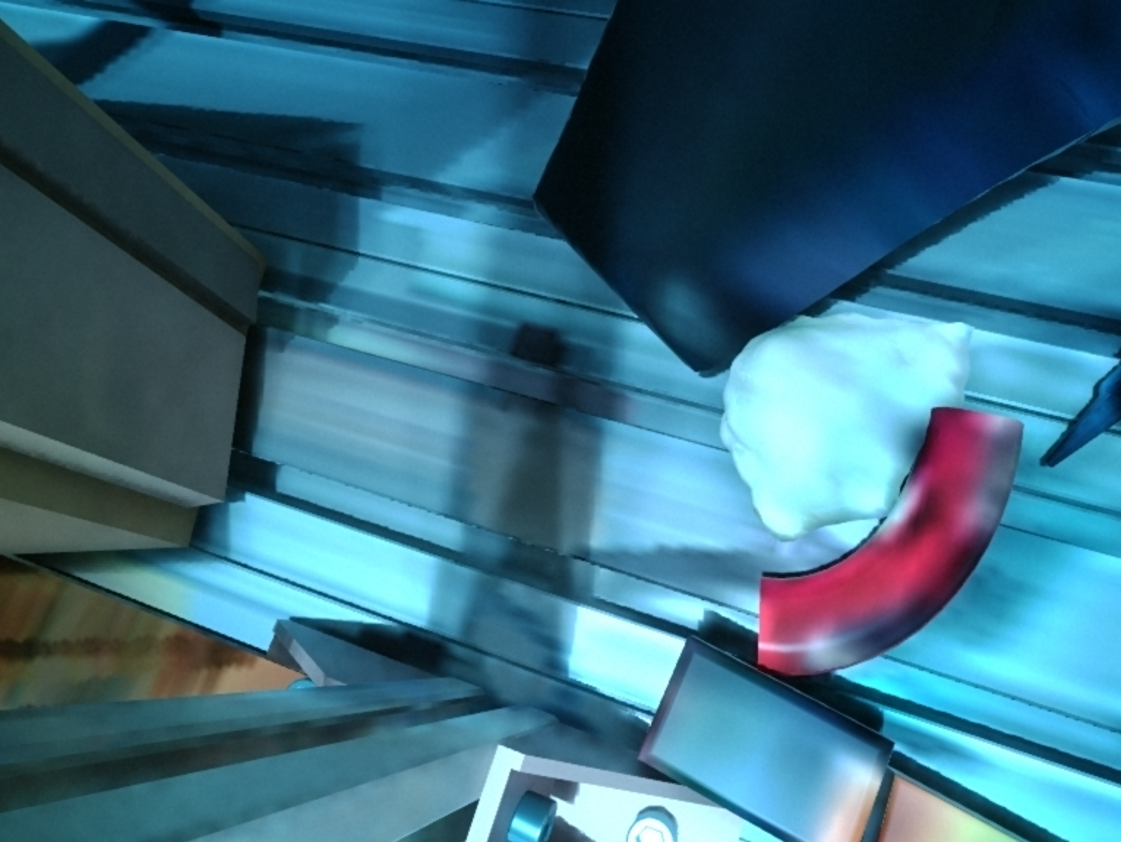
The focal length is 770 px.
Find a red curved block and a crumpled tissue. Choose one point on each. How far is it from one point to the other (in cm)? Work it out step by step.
Red curved block: pixel (941, 520), depth ≈ 15.9 cm
Crumpled tissue: pixel (808, 425), depth ≈ 16.1 cm
Gap in the image plane ≈ 3.3 cm
Depth gap = 16.1 − 15.9 = 0.2 cm
Total distance = √(gap in the image plane² + depth gap²) = √(3.3² + 0.2²) = 3.3 cm
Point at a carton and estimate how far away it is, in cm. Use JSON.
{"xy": [5, 106], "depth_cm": 14.2}
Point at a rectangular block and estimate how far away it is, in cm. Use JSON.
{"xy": [836, 775], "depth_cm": 14.3}
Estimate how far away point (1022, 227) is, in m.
0.19
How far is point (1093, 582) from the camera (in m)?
0.16
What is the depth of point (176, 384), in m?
0.18
